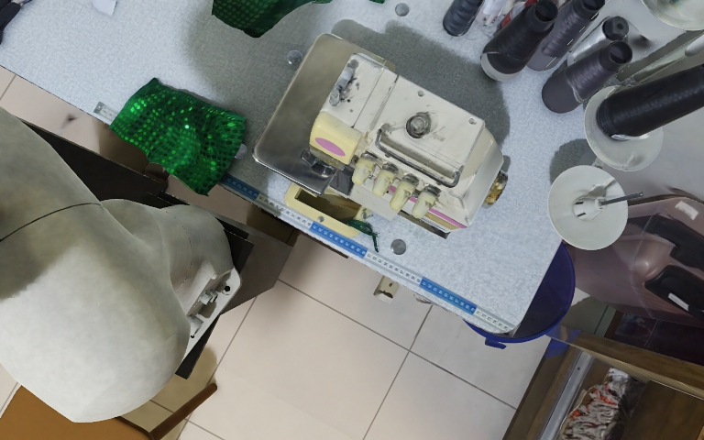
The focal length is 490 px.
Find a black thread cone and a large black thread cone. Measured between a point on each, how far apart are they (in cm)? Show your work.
Black thread cone: at (506, 55), depth: about 74.5 cm
Large black thread cone: at (649, 114), depth: about 63.8 cm
Gap across the image: about 19.1 cm
Depth gap = 74.5 - 63.8 = 10.7 cm
Straight-line distance = sqrt(gap across the image^2 + depth gap^2) = sqrt(19.1^2 + 10.7^2) = 21.9 cm
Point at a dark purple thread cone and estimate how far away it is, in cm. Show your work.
Pixel: (578, 85)
Edges: (546, 106), (626, 42)
Size in the image = sqrt((626 - 546)^2 + (106 - 42)^2) = 102 px
Physical size: about 16.3 cm
Distance = focal length * physical size / size in the image = 490 * 16.3 / 102 = 78.3 cm
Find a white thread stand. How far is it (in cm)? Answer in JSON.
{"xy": [586, 206], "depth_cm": 68.2}
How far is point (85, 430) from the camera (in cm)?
103.5
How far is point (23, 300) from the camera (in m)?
0.286
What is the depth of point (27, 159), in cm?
31.6
